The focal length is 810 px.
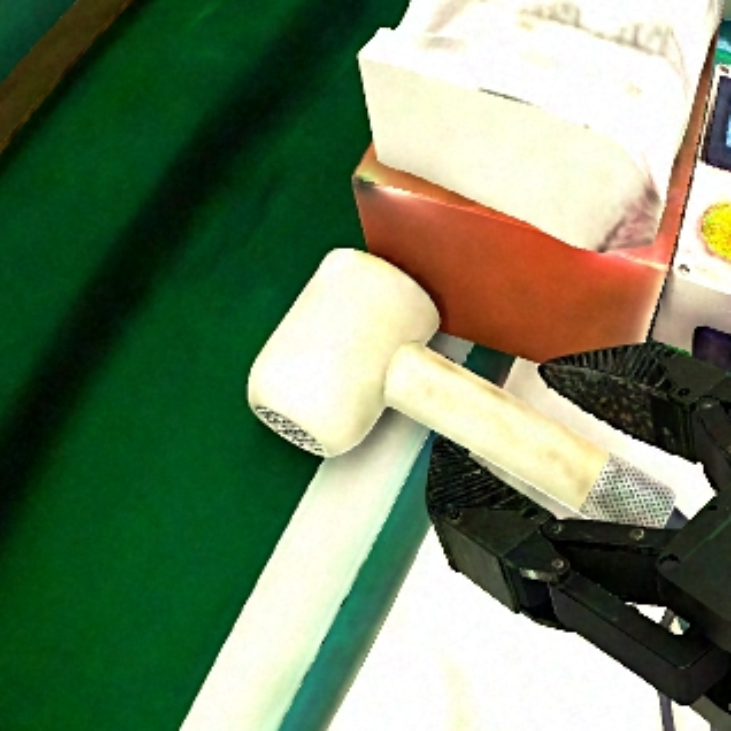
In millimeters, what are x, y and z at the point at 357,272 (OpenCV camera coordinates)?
(-4, -52, 453)

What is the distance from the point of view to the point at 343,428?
0.438 metres

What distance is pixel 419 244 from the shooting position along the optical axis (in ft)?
1.450

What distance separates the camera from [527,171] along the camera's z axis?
35.8cm

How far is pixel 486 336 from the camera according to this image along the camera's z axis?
498 mm

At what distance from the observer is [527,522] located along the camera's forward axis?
0.244 meters

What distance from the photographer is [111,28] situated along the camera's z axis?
2.432 ft

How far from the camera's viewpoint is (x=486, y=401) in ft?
1.437

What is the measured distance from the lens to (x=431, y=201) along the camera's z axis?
1.326 feet

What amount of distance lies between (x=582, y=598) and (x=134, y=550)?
33.4 cm

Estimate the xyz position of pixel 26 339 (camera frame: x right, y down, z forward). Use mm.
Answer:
(-248, -27, 567)

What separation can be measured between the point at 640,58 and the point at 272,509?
0.323 metres
